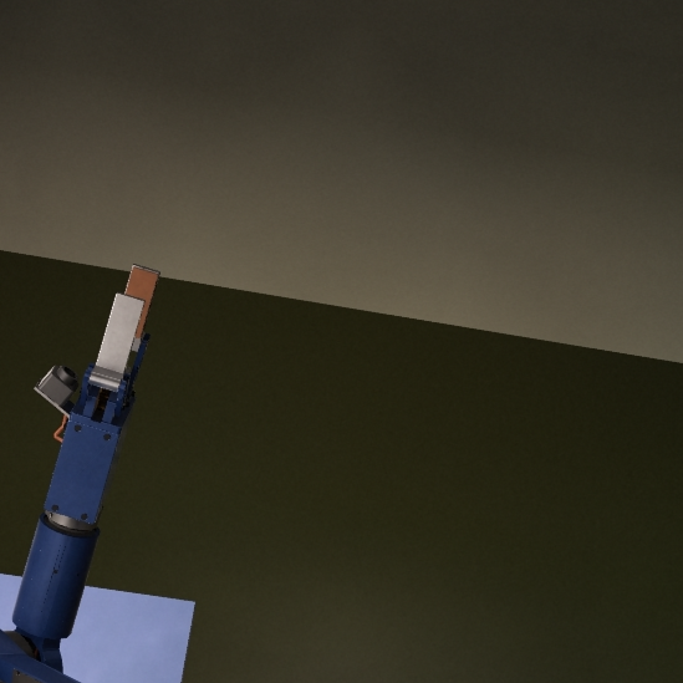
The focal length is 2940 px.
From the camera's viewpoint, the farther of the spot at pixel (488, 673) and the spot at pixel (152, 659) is the spot at pixel (488, 673).
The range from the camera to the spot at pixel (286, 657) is 3.7 metres.
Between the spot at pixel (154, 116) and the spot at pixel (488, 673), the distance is 0.9 metres.
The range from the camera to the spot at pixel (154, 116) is 4.1 metres.
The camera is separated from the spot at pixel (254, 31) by 4.0 metres.
